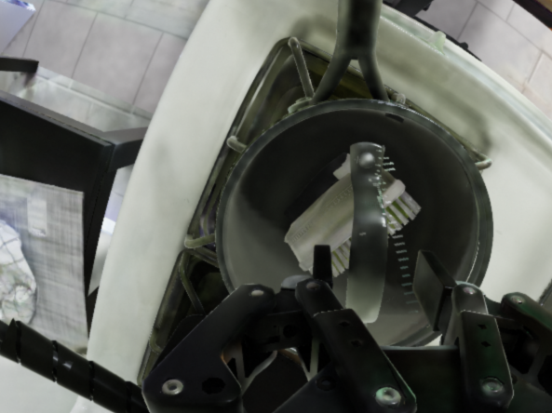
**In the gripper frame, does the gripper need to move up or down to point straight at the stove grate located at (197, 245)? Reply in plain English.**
Move down.

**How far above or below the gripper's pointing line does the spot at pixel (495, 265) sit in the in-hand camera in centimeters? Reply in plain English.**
The spot at pixel (495, 265) is 8.3 cm down.

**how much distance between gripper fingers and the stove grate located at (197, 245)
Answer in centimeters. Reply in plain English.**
Something like 18.4 cm.

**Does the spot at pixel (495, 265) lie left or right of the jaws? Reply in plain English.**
It's right for the spot at pixel (495, 265).

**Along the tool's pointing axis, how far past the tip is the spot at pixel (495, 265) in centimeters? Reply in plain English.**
Around 17.1 cm forward.

